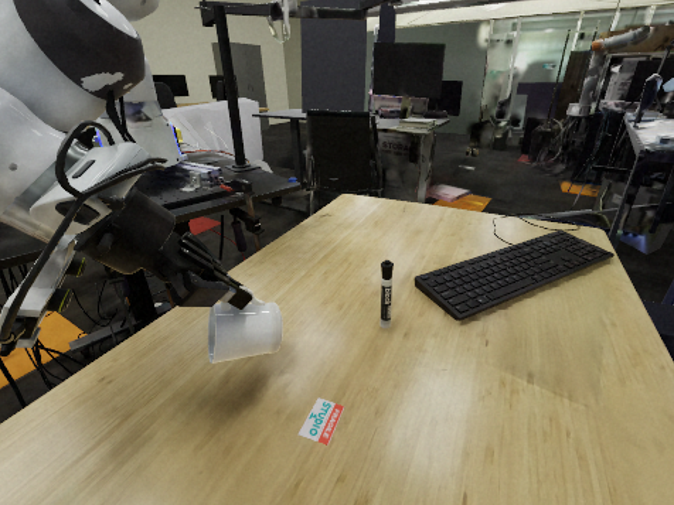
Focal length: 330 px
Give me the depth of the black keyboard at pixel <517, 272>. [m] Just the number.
0.626
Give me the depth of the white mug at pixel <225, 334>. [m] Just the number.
0.406
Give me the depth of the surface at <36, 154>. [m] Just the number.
0.261
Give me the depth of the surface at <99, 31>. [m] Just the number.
0.279
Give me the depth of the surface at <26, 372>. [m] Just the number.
1.498
